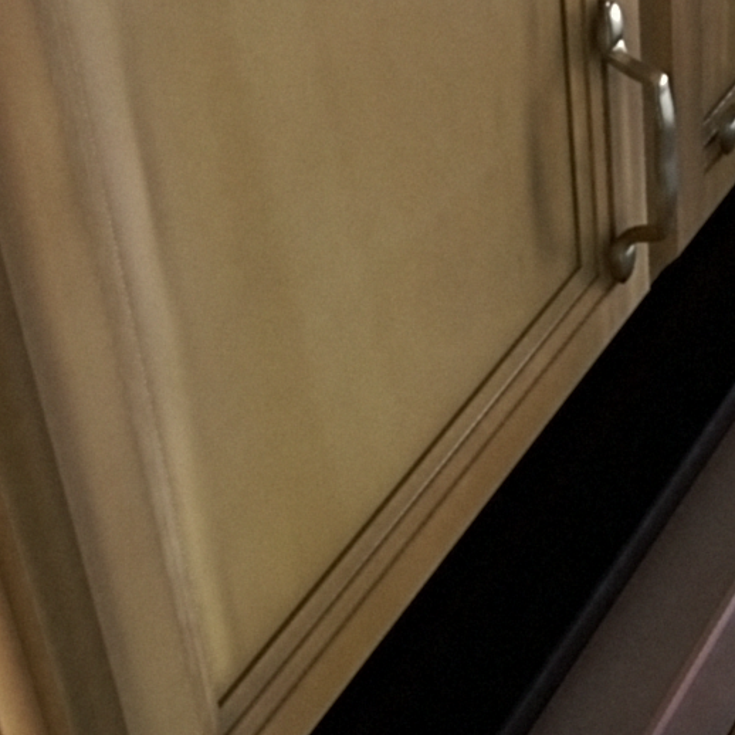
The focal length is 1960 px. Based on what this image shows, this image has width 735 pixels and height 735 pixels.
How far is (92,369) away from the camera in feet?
1.608

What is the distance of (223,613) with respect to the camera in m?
0.599

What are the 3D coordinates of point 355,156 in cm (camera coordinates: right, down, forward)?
(-0.4, -6.4, 59.5)

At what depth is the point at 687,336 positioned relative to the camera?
846 mm

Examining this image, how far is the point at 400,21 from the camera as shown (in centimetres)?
59.8

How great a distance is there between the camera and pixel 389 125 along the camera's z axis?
0.609 m

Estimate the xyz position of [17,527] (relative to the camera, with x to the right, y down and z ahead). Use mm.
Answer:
(-87, 39, 496)

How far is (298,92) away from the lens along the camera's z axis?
557 mm

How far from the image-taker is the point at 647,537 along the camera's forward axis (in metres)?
0.770

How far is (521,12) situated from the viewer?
66.9 centimetres

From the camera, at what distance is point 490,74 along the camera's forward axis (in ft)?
2.165

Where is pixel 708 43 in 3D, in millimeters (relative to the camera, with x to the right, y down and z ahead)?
(146, -139, 829)
